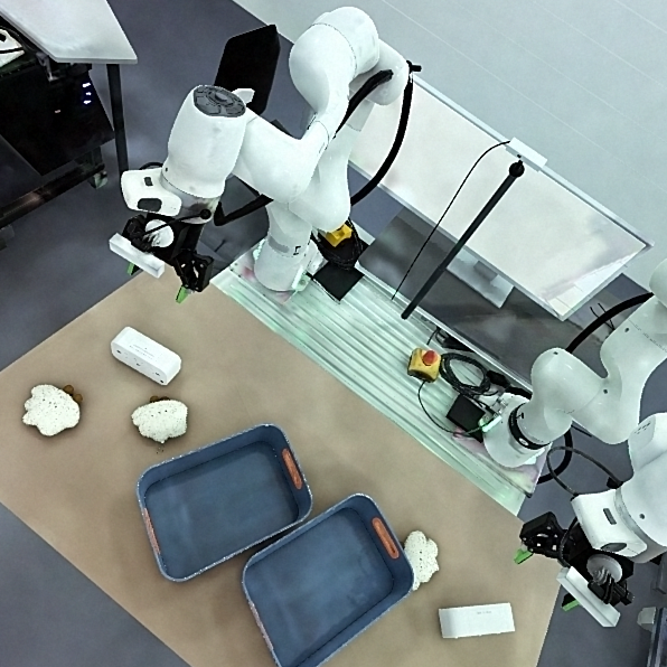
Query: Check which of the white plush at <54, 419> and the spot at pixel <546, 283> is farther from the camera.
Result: The spot at pixel <546, 283>.
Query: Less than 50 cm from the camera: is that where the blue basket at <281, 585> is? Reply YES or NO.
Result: NO.
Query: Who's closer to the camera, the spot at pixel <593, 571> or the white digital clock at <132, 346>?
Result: The spot at pixel <593, 571>.
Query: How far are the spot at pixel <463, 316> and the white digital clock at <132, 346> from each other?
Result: 96.0 cm.
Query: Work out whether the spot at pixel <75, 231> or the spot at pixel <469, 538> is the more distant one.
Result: The spot at pixel <75, 231>.
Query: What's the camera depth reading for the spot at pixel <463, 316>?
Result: 153.3 cm.
